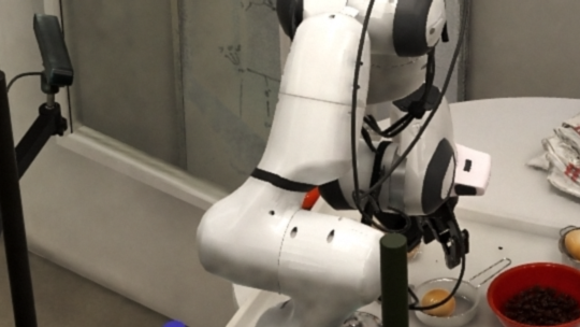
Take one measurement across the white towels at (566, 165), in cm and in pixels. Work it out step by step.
Physical span ≈ 6.2 cm
Endpoints: (553, 184), (576, 151)
Span in pixels = √((576 − 553)² + (184 − 151)²) = 40 px
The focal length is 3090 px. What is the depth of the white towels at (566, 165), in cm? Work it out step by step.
Depth = focal length × physical span / span in pixels = 3090 × 6.2 / 40 = 478.9 cm
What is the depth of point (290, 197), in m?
3.867
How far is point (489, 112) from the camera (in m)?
5.025
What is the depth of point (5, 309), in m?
5.902
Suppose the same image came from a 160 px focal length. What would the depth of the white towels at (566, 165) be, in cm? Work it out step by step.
Depth = focal length × physical span / span in pixels = 160 × 6.2 / 40 = 24.8 cm
